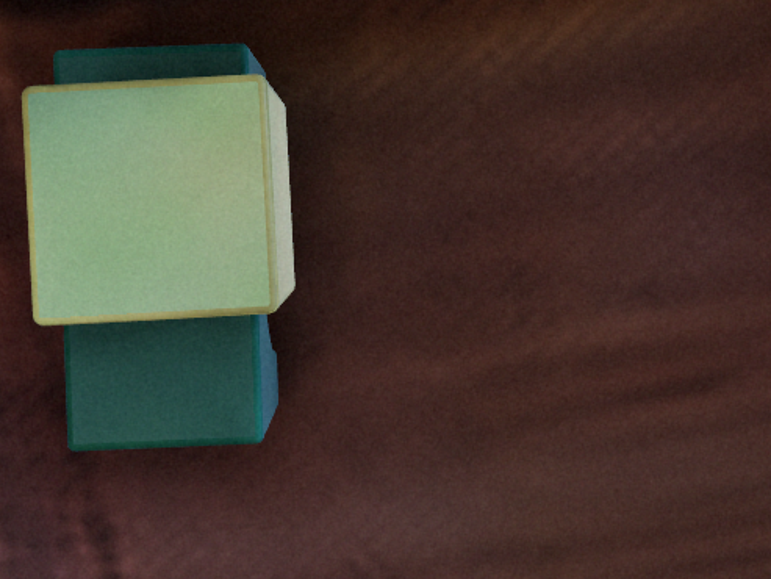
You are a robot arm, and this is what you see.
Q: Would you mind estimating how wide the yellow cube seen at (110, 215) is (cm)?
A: 3.3cm
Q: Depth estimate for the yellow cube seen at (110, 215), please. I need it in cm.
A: 12.0cm
